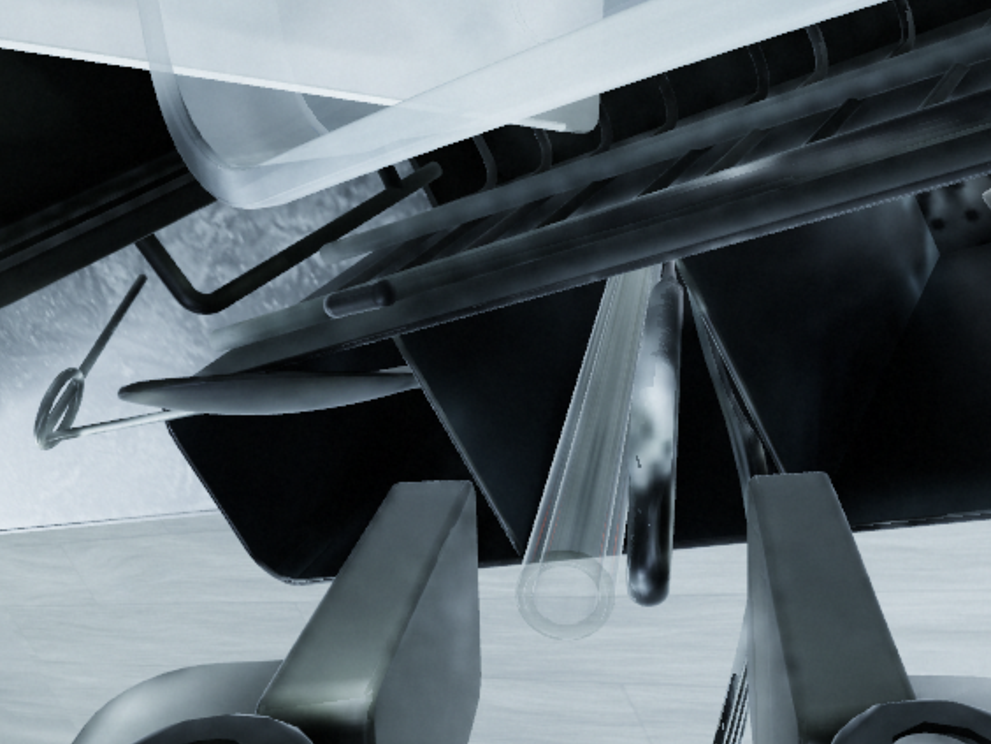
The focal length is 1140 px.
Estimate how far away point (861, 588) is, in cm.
7.9
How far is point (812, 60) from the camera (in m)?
0.32
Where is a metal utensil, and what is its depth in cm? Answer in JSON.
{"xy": [652, 465], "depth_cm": 9.6}
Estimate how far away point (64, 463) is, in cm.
66.3
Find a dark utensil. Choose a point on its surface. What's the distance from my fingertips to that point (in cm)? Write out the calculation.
Where the fingertips would meet: at (599, 592), depth ≈ 10.2 cm
Dark utensil: at (201, 393), depth ≈ 23.0 cm
Forward = object depth - fingertip depth = 23.0 - 10.2 = 12.8 cm
Right of the fingertips ≈ -8.7 cm
Down from the fingertips ≈ -0.1 cm
Straight-line distance = √(forward² + right² + down²) = √(12.8² + (-8.7)² + (-0.1)²) = 15.5 cm
